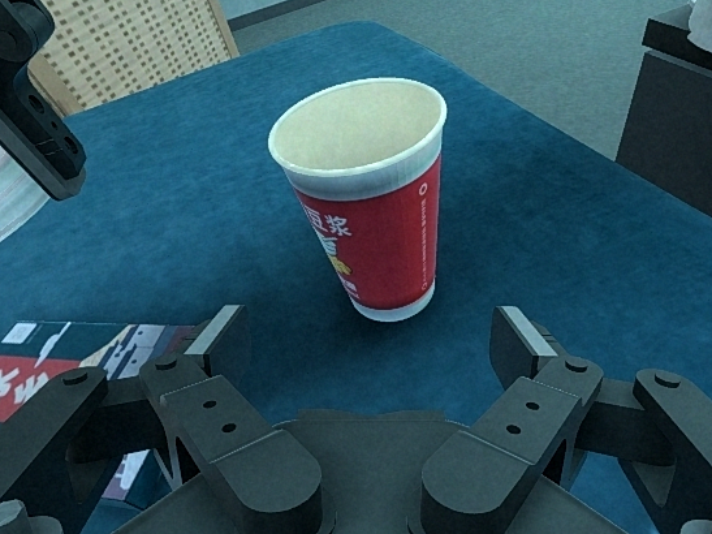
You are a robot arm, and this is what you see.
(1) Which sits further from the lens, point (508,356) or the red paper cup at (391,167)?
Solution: red paper cup at (391,167)
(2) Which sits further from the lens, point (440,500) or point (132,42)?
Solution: point (132,42)
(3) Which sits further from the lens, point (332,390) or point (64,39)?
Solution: point (64,39)
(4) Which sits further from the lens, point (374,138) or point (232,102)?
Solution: point (232,102)
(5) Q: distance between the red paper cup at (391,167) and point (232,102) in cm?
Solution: 42.0
